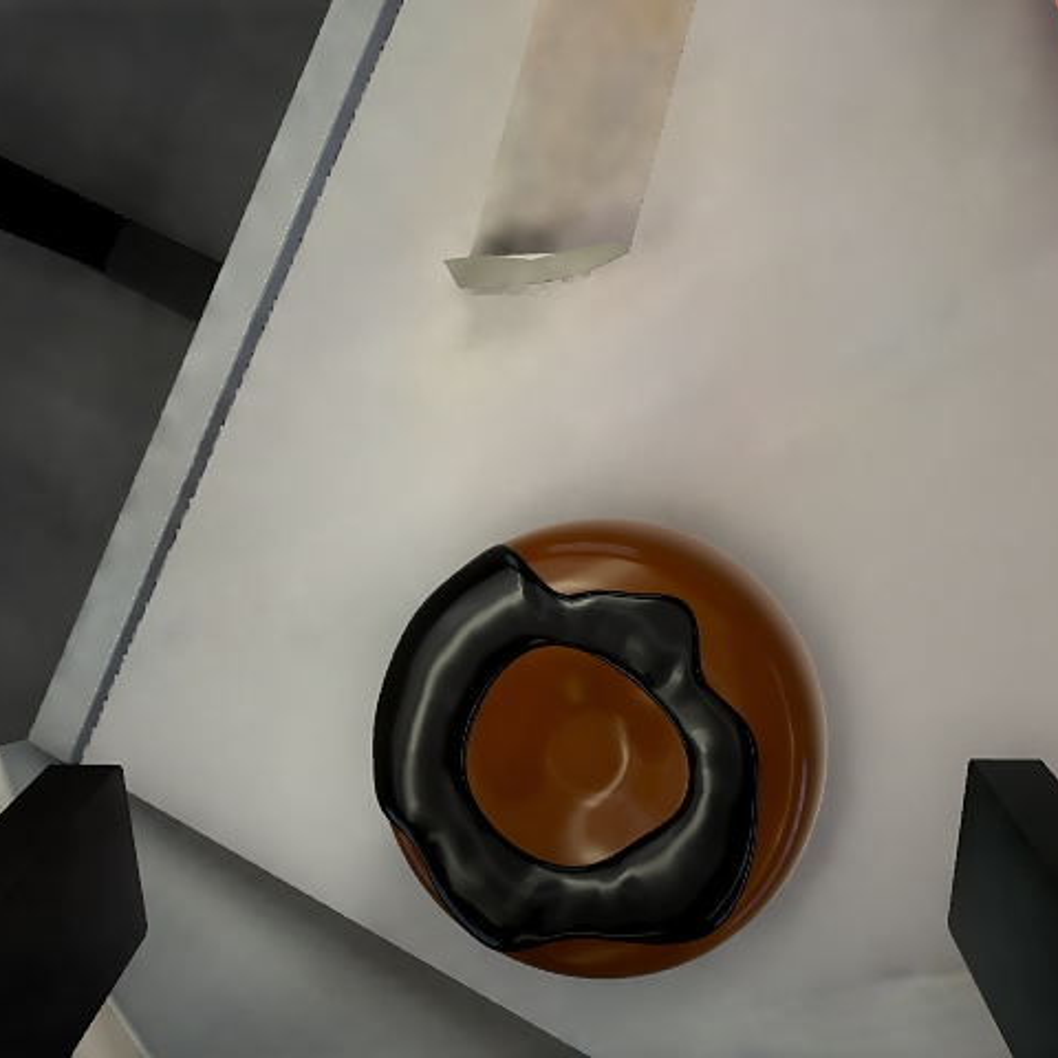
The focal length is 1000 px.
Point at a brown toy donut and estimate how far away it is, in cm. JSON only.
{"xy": [525, 743], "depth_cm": 12.7}
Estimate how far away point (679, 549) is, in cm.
12.5
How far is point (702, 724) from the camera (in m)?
0.119
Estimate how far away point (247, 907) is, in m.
0.156
